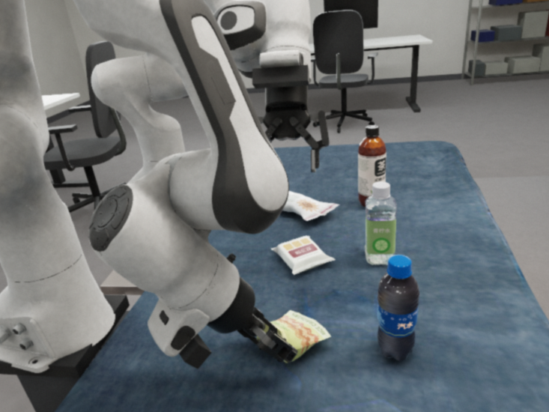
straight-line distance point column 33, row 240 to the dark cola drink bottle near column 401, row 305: 20.3 in
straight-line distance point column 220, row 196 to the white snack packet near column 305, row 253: 17.8 in
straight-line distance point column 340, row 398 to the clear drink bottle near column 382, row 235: 13.0 in
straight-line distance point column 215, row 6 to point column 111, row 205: 23.3 in
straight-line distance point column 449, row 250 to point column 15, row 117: 31.1 in
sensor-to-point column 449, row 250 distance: 33.4 in
